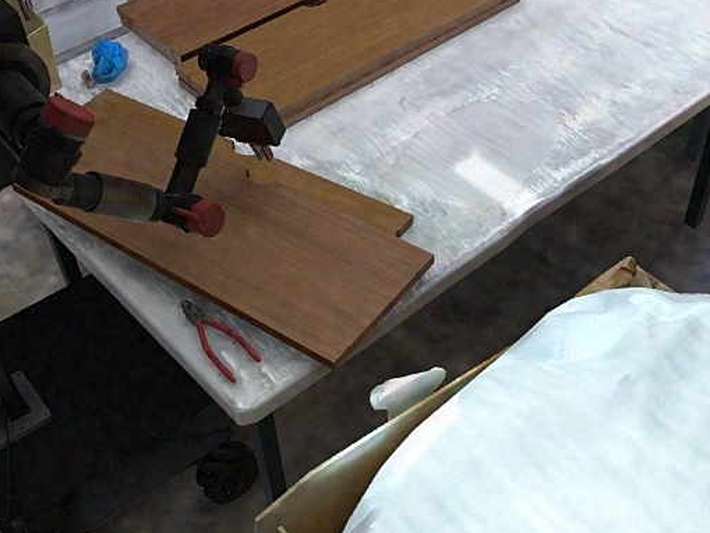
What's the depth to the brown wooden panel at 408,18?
The distance between the lens and the brown wooden panel at 408,18 is 7.9 feet.
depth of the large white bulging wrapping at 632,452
As far as I can tell, the large white bulging wrapping at 632,452 is 3.8 feet from the camera.
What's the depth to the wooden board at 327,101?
The wooden board at 327,101 has a depth from the camera of 7.4 feet.
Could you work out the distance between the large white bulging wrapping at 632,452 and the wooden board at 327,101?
The large white bulging wrapping at 632,452 and the wooden board at 327,101 sit about 4.3 feet from each other.
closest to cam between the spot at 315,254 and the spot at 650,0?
Looking at the spot at 315,254 and the spot at 650,0, the camera sits closer to the spot at 315,254.
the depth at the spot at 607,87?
The picture puts the spot at 607,87 at a depth of 7.4 feet.
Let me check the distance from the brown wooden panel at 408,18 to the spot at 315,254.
The segment joining the brown wooden panel at 408,18 and the spot at 315,254 has a length of 2.8 feet.
